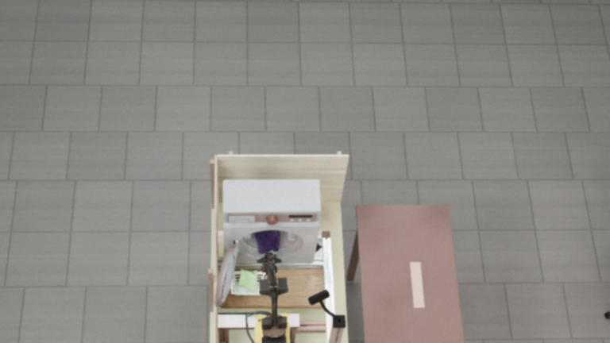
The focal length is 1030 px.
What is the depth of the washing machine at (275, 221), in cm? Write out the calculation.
True size ≈ 37.6 cm
Opposite edges: (223, 221), (320, 221)
Apparent size = 320 - 223 = 97 px
Depth = focal length × true size / apparent size = 1030 × 37.6 / 97 = 399.3 cm
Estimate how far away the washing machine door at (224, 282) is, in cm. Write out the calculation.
True size ≈ 23.9 cm
Opposite edges: (219, 304), (233, 244)
Apparent size = √((233 - 219)² + (304 - 244)²) = 62 px
Depth = focal length × true size / apparent size = 1030 × 23.9 / 62 = 397.0 cm
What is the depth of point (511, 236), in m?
5.431
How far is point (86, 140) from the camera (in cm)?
557.9
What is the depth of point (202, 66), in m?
5.860
